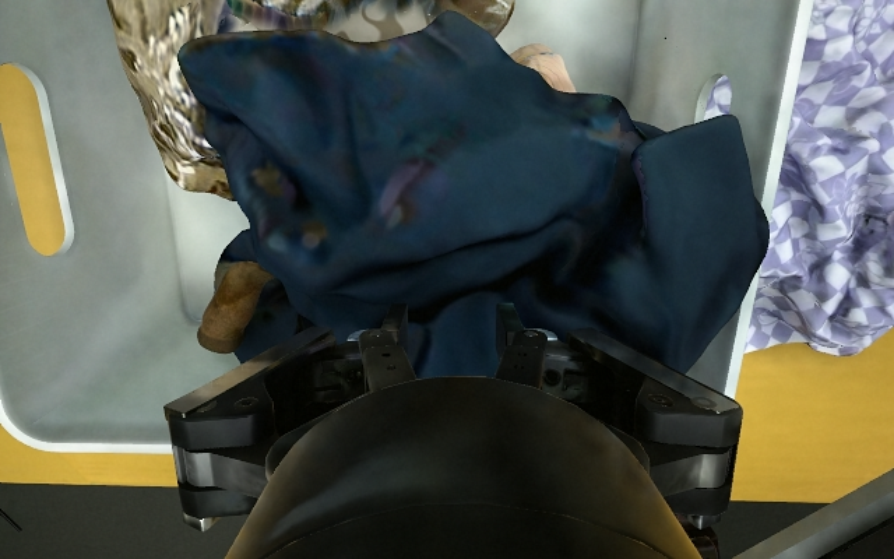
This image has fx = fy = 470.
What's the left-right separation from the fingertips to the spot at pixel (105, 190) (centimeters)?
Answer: 22.5 cm left
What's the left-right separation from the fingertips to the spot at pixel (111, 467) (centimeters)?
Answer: 31.9 cm left
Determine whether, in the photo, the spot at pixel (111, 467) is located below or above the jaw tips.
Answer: Below
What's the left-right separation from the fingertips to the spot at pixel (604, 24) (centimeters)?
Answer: 11.1 cm right
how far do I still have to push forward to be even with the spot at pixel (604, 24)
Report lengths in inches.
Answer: Roughly 6.8 in
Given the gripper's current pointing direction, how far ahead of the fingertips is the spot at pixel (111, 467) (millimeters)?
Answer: Roughly 189 mm
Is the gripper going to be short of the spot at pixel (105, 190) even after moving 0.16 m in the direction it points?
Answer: No
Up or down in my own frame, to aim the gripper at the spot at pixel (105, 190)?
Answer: Up
